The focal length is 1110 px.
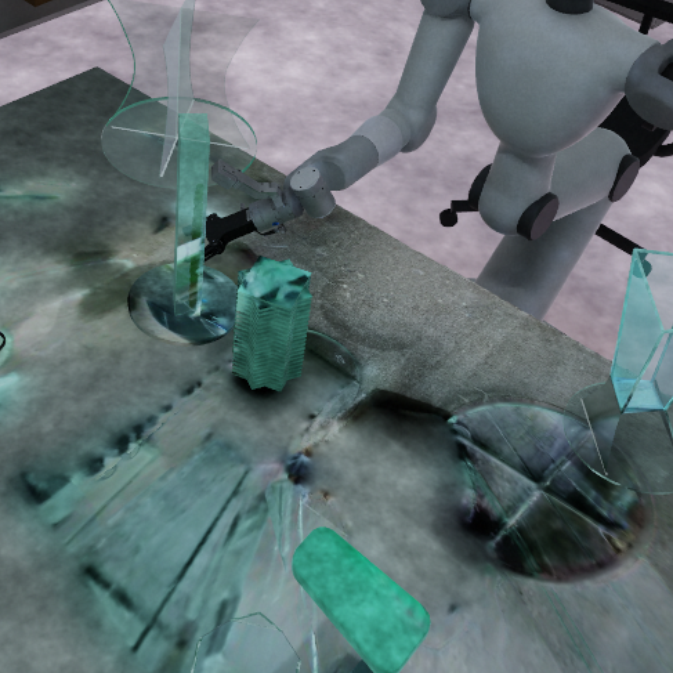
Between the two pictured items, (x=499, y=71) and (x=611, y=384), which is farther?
(x=499, y=71)

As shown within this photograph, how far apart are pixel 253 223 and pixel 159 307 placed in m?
0.24

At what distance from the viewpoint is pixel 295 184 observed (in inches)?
79.35

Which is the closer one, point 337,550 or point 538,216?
point 337,550

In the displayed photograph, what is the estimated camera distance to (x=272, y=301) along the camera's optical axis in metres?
1.75

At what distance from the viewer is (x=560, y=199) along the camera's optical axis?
2292 mm

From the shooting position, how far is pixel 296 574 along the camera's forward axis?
4.937 ft

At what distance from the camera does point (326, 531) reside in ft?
5.08

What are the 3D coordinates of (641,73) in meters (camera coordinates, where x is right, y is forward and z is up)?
(0.507, 1.902, 0.442)

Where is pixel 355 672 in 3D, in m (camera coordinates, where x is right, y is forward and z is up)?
(0.022, 1.538, -0.446)

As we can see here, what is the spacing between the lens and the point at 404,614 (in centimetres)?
147.8

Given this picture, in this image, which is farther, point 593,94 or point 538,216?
point 538,216

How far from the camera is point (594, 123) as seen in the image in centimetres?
203.3

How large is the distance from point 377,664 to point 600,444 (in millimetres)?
632

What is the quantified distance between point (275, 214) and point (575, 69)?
57.9 cm

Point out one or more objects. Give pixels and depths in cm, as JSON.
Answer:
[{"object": "tall green column", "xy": [180, 286], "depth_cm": 191.2}, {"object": "tapered glass container", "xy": [640, 420], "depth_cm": 194.4}]

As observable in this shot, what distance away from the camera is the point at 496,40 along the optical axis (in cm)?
199.8

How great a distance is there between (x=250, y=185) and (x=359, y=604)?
83.1 centimetres
